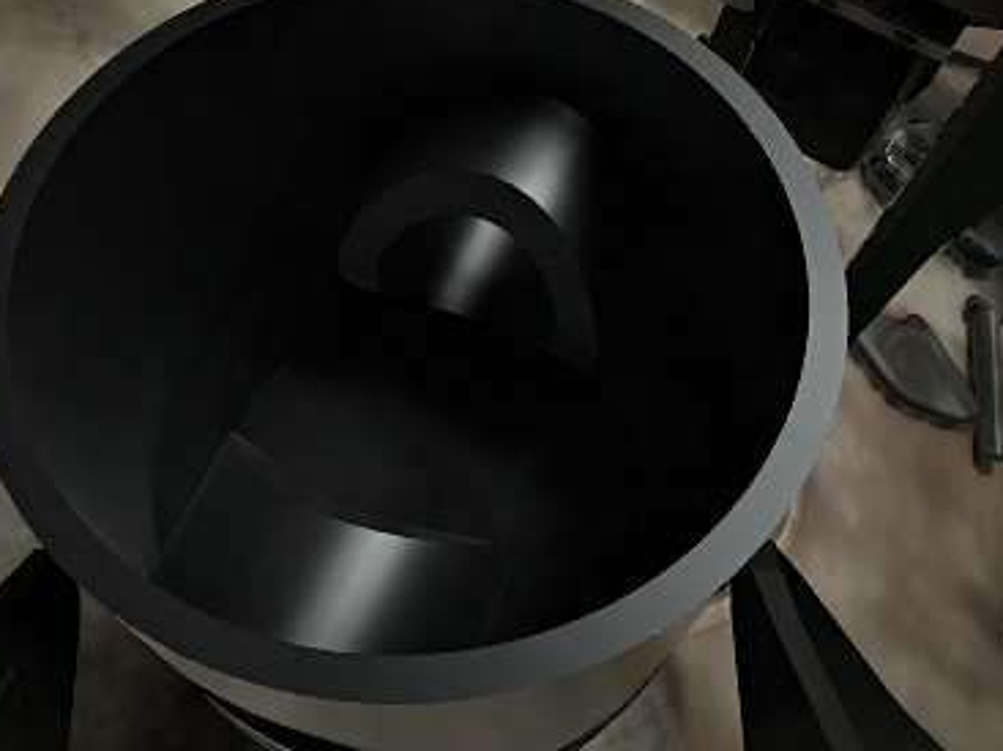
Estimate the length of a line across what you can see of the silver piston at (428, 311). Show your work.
Physical span ≈ 10.3 cm
Endpoints: (139, 636), (680, 29)
Span in the image = √((680 − 139)² + (636 − 29)²) = 813 px
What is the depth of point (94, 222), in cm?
14.5
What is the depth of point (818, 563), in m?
0.280
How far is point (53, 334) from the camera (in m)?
0.134
